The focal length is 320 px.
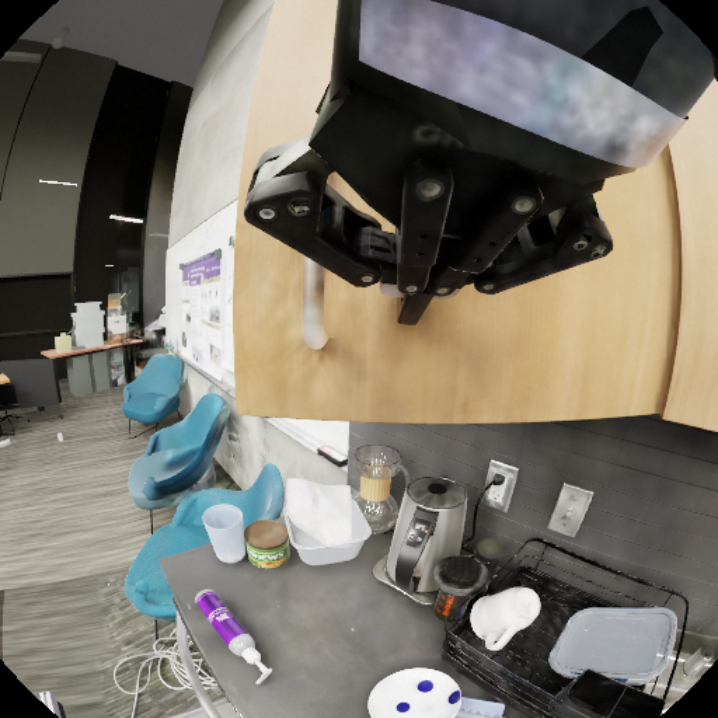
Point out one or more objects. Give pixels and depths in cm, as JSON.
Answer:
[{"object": "dark coffee container", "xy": [455, 579], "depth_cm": 43.9}, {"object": "translucent blue cup", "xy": [225, 522], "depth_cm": 64.1}, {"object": "black dish rack", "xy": [513, 665], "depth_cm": 32.6}, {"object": "glass coffee maker", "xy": [379, 518], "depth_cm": 71.8}, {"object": "purple pump bottle", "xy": [219, 613], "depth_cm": 40.9}, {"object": "clear container", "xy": [585, 634], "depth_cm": 29.3}]

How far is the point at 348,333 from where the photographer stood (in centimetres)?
17.8

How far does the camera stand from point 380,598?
53.2cm

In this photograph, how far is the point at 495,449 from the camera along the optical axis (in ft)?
1.98

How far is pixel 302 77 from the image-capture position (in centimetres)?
14.6

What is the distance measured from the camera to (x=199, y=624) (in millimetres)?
407

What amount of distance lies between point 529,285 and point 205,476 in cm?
190.7

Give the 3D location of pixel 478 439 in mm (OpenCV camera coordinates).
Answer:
(252, 169, 630)

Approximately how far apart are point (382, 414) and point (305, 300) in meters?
0.08

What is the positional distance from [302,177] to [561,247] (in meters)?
0.09

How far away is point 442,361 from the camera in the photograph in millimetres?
181

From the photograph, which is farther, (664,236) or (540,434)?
(540,434)

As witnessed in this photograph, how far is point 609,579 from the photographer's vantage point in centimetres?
40.2

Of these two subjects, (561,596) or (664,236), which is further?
(561,596)

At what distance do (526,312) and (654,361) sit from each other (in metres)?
0.14

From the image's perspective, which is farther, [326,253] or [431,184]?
[326,253]

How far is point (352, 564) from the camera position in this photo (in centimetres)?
63.1

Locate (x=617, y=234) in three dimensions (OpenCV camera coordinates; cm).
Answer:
(18.3, -8.8, 16.4)
